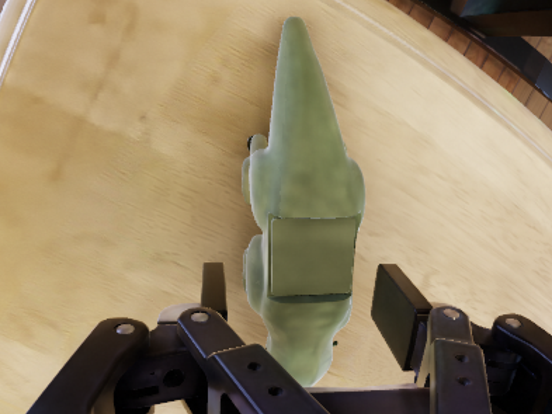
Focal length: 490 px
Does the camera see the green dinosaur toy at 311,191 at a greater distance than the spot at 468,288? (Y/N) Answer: N
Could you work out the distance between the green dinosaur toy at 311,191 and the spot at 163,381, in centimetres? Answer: 8.0cm
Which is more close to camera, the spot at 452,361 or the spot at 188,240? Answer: the spot at 452,361
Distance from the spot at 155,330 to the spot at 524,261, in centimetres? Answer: 21.0cm
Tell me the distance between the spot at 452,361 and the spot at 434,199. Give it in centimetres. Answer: 14.1cm
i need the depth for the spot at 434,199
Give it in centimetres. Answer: 22.8cm
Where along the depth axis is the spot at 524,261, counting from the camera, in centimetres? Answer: 24.5cm
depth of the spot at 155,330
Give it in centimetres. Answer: 12.0cm
